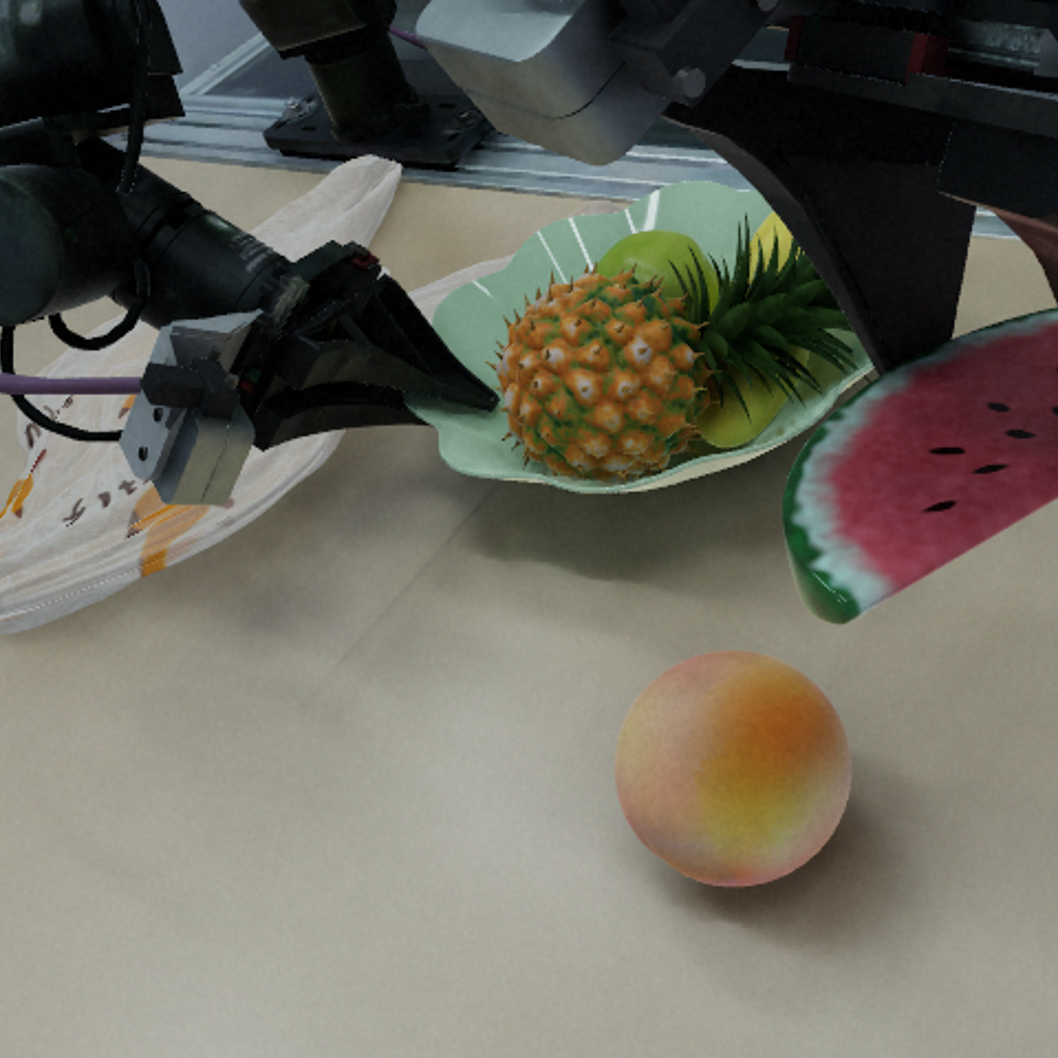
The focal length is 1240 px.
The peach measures 7.4 cm across.
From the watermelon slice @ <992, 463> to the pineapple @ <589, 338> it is 25.2 cm.
